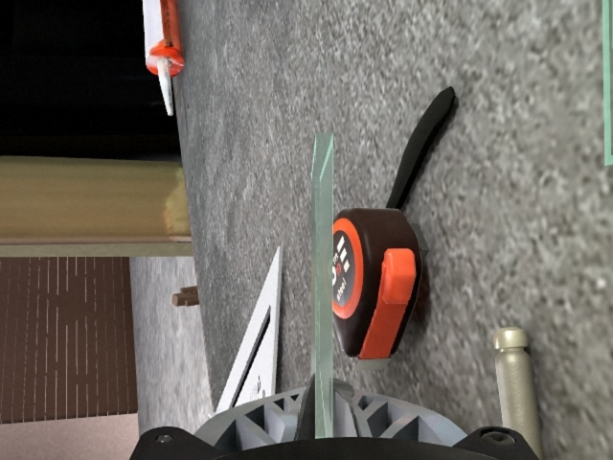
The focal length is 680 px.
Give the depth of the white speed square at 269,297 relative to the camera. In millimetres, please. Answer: 565 millimetres
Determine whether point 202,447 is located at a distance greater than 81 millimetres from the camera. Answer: Yes
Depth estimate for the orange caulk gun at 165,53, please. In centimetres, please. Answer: 98.4 centimetres
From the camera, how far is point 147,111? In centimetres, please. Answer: 199.8 centimetres
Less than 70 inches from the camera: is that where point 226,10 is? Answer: Yes
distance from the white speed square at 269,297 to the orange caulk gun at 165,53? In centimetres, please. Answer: 55.2 centimetres
